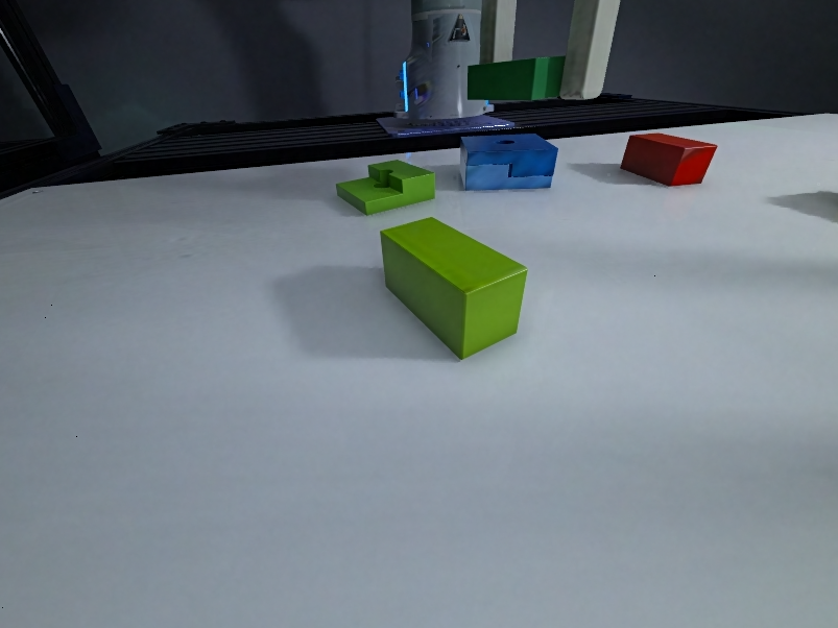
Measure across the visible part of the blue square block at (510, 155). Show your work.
Physical size ≈ 7.1 cm
Endpoints: (463, 157), (557, 154)
Size in the image = √((557 - 463)² + (157 - 154)²) = 94 px
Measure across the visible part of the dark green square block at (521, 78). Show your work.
Physical size ≈ 6.2 cm
Endpoints: (467, 83), (562, 76)
Size in the image = √((562 - 467)² + (83 - 76)²) = 95 px
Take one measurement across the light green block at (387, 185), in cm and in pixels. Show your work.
Physical size ≈ 7.9 cm
Endpoints: (340, 197), (435, 173)
Size in the image = √((435 - 340)² + (197 - 173)²) = 98 px
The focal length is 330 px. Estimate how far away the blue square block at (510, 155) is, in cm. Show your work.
Depth = focal length · physical size / size in the image = 330 · 7.1 / 94 = 24.9 cm
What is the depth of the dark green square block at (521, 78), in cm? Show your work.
Depth = focal length · physical size / size in the image = 330 · 6.2 / 95 = 21.5 cm
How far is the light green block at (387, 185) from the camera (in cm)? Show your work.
Depth = focal length · physical size / size in the image = 330 · 7.9 / 98 = 26.6 cm
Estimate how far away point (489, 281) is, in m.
0.107
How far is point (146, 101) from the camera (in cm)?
95.1
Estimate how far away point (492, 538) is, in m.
0.074
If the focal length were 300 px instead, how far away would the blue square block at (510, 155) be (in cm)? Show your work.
Depth = focal length · physical size / size in the image = 300 · 7.1 / 94 = 22.7 cm
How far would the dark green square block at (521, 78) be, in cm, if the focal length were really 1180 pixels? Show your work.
Depth = focal length · physical size / size in the image = 1180 · 6.2 / 95 = 77.0 cm
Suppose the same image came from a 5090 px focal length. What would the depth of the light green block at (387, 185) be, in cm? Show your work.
Depth = focal length · physical size / size in the image = 5090 · 7.9 / 98 = 410.3 cm
